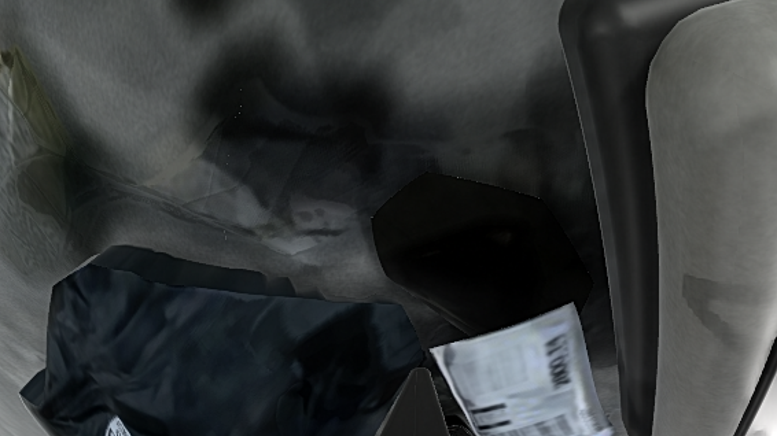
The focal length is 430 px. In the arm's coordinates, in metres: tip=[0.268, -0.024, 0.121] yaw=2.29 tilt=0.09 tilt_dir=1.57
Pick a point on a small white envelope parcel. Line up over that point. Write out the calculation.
Small white envelope parcel: at (497, 385)
Where the gripper would land: (409, 125)
Error right in the image: about 0.062 m
Error up in the image: about -0.194 m
Image right, in the arm's axes = (cos(yaw), sin(yaw)) = (cos(2.29), sin(2.29)) = (-0.659, 0.752)
Image up, in the arm's axes = (-sin(yaw), cos(yaw)) = (-0.752, -0.659)
Move = error right * image right + error up * image up = 0.062 * (-0.659, 0.752) + (-0.194) * (-0.752, -0.659) = (0.105, 0.174) m
Goal = tip + move = (0.268, -0.024) + (0.105, 0.174) = (0.373, 0.150) m
Length of the move = sqrt(0.105^2 + 0.174^2) = 0.203 m
Lined up already (within 0.02 m)? 0.203 >= 0.02, so no
